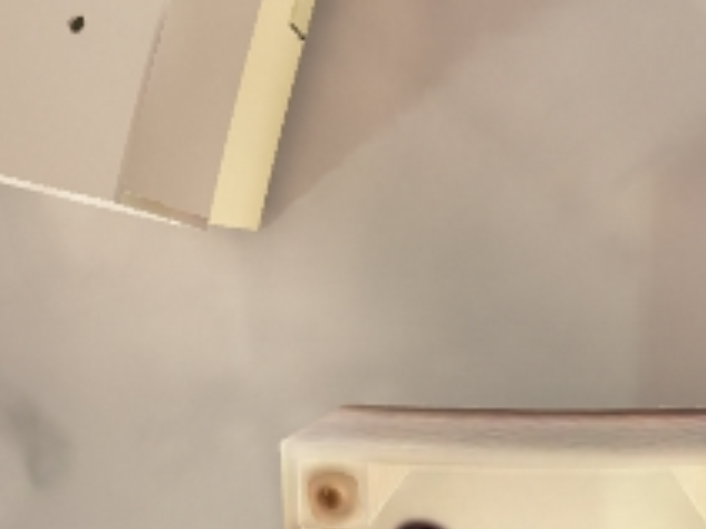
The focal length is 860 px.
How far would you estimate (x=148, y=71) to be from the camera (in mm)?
123

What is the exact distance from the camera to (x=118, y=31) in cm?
12.2

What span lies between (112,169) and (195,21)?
1.13 inches

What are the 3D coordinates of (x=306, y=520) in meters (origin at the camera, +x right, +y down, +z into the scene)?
(-0.007, 0.034, 0.114)

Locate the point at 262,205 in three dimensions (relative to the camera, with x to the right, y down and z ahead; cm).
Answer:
(-2.0, -1.3, 19.1)

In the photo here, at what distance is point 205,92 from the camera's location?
143mm

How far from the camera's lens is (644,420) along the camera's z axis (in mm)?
125

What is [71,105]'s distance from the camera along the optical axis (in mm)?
124

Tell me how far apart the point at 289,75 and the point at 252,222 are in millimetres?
33

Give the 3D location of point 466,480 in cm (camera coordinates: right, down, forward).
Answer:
(1.8, 3.6, 14.1)

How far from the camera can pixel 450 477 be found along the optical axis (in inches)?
5.57

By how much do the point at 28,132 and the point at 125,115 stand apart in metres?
0.02

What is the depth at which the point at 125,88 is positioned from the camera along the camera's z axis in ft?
0.40

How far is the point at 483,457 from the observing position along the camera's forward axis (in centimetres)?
10.7

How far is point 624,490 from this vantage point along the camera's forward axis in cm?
13.5
